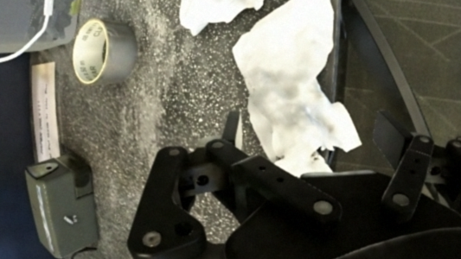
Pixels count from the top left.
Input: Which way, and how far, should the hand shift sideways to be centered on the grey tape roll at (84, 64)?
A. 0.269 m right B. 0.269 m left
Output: B. 0.269 m left
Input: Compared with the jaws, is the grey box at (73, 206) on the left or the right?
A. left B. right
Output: A. left
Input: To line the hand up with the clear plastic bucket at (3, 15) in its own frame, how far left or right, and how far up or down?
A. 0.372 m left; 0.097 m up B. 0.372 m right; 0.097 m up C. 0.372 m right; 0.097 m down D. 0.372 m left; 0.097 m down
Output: A. 0.372 m left; 0.097 m up
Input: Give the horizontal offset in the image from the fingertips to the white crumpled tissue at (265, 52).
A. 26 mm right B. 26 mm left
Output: B. 26 mm left
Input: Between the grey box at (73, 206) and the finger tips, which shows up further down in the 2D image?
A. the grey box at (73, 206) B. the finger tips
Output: A. the grey box at (73, 206)
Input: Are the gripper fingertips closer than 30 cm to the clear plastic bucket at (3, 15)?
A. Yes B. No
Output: B. No
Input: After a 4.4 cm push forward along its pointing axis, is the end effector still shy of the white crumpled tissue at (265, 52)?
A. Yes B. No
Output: A. Yes
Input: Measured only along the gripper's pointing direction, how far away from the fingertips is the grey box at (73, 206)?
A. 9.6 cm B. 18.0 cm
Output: A. 9.6 cm
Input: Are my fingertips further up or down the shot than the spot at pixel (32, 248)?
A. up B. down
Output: A. up
